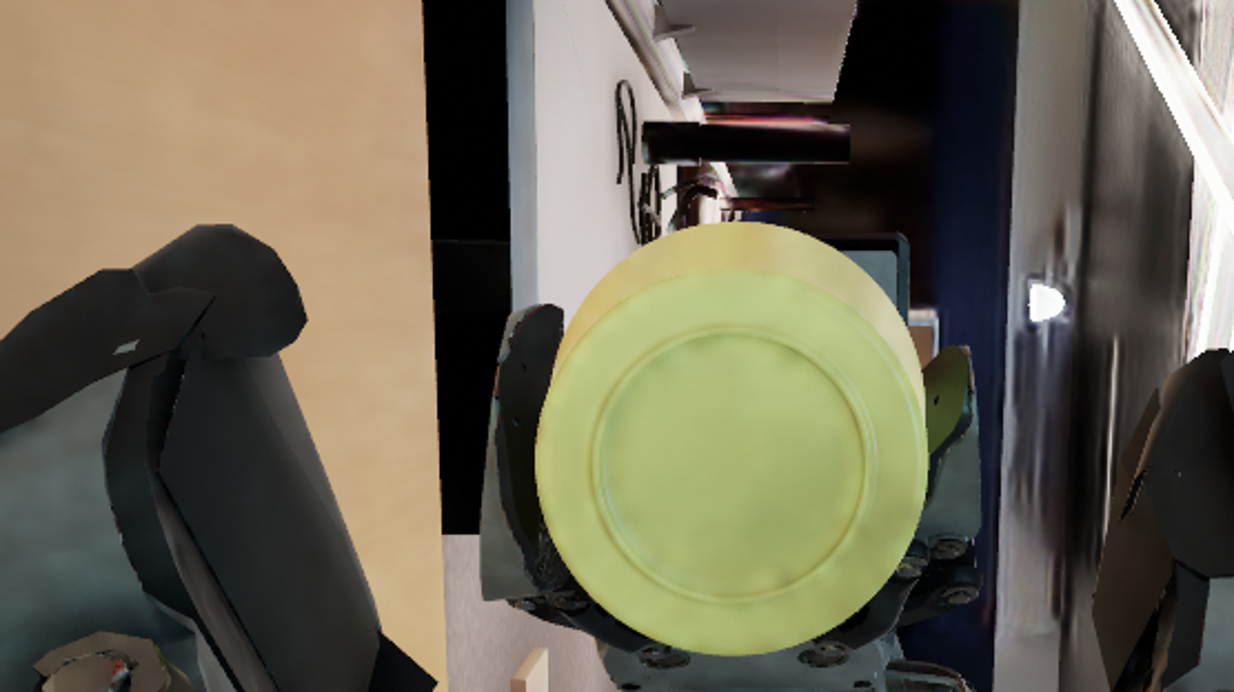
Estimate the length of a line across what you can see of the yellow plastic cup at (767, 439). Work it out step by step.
Real span ~ 5.2 cm
Endpoints: (537, 439), (927, 439)
Span in the image = 927 - 537 = 390 px
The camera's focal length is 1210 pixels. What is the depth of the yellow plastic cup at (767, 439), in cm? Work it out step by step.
Depth = focal length * real span / span in the image = 1210 * 5.2 / 390 = 16.1 cm
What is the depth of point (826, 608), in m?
0.166
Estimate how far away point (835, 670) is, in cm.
30.7
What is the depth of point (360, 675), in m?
0.123
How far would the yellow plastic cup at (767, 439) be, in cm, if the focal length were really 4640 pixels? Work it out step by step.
Depth = focal length * real span / span in the image = 4640 * 5.2 / 390 = 61.9 cm
